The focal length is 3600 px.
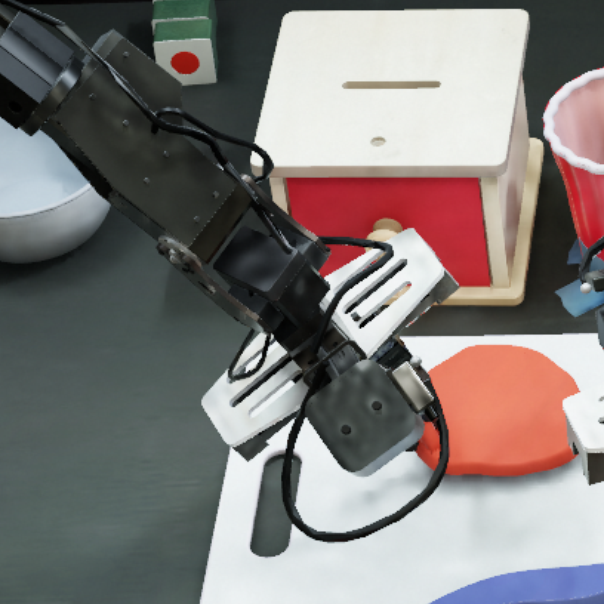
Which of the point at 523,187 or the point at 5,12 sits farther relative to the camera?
the point at 523,187

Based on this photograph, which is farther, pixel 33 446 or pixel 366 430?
pixel 33 446

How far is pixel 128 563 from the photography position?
6.584ft

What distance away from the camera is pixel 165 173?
1835 mm

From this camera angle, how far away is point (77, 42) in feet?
5.987

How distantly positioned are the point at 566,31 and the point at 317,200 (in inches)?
11.62

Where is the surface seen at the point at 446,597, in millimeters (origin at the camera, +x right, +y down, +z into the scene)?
(77, 158, 1929)

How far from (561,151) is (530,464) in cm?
18.7

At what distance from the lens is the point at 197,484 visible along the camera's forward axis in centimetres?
204.8

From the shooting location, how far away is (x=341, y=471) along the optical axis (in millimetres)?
2033

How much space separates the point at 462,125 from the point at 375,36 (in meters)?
0.106

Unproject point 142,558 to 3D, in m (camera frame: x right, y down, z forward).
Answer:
(-0.089, 0.143, 2.008)

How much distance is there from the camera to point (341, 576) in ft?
6.465

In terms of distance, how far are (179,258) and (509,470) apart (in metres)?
0.261

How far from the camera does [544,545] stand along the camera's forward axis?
1970 mm

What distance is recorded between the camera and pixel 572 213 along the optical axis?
2114mm

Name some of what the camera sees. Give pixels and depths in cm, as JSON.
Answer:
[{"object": "sushi slice", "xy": [182, 52], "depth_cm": 231.2}]
